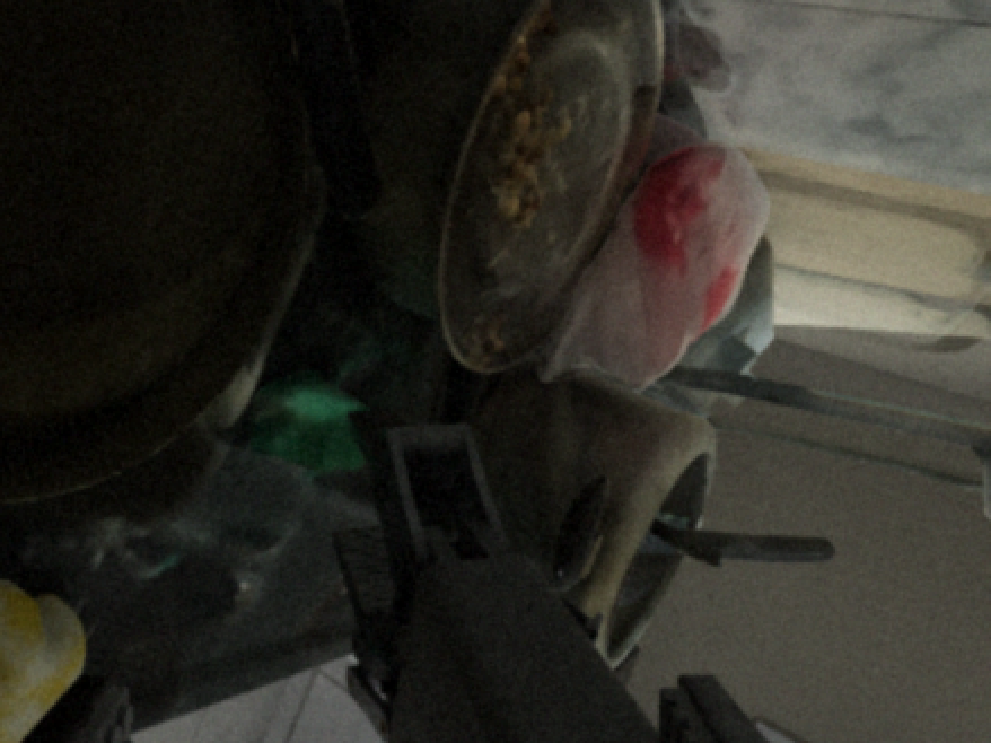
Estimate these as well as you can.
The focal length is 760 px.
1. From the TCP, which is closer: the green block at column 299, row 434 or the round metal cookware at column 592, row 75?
green block
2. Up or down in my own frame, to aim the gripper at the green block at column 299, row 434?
down
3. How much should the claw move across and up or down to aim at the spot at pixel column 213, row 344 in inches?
3.0 left, 1.0 up
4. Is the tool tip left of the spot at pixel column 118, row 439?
No.
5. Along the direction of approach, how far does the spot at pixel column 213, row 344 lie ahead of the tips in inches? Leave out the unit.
7.5
